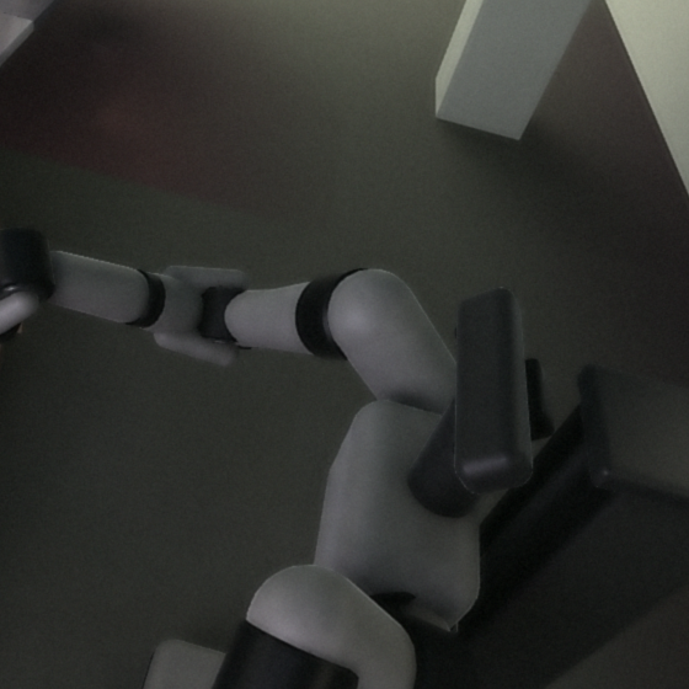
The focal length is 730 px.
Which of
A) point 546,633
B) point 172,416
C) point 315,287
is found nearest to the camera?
point 546,633

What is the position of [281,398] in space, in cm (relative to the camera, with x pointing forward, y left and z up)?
(217.9, 19.4, -16.2)

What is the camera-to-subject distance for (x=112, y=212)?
2.600 m

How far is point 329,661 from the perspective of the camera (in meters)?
0.427

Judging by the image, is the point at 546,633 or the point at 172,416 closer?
the point at 546,633

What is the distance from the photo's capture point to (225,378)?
85.45 inches

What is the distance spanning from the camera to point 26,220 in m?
2.432

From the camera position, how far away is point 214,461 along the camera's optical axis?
193.1 cm

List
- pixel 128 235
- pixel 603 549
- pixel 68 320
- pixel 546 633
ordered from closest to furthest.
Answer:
pixel 603 549 → pixel 546 633 → pixel 68 320 → pixel 128 235

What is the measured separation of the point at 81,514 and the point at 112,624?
30.0cm

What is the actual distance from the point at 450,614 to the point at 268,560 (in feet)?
4.203

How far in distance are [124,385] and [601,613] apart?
1.653 meters

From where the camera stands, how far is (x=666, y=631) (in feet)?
6.481

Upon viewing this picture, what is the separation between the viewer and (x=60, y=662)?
1418 mm

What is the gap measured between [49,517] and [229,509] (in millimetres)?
453

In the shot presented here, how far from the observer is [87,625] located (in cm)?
149.5

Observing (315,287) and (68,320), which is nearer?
(315,287)

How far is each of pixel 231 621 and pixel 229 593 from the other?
0.072m

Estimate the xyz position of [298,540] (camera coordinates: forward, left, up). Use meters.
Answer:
(1.830, 0.119, -0.503)

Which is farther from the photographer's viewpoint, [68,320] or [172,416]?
[68,320]

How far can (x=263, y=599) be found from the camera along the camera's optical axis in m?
0.448

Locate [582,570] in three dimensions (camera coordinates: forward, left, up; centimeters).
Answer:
(57.5, -18.0, -17.4)

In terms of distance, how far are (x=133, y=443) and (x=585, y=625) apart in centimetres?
148.3
